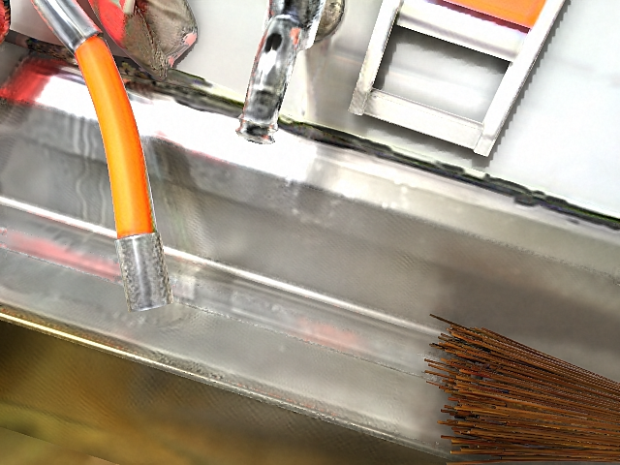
What's farther from the viewpoint: the brown whisk brush at (498, 395) or the spot at pixel (267, 133)? Tell me briefly. Answer: That's the brown whisk brush at (498, 395).
What's farther from the viewpoint: the chrome tap at (282, 41) or the orange hose at (145, 272)? Tell me briefly. Answer: That's the orange hose.
What's farther from the viewpoint: the spot at pixel (152, 53) or the spot at pixel (135, 287)? Tell me briefly. Answer: That's the spot at pixel (152, 53).
What's farther from the viewpoint: the spot at pixel (501, 420) or the spot at pixel (246, 122)? Tell me briefly. Answer: That's the spot at pixel (501, 420).
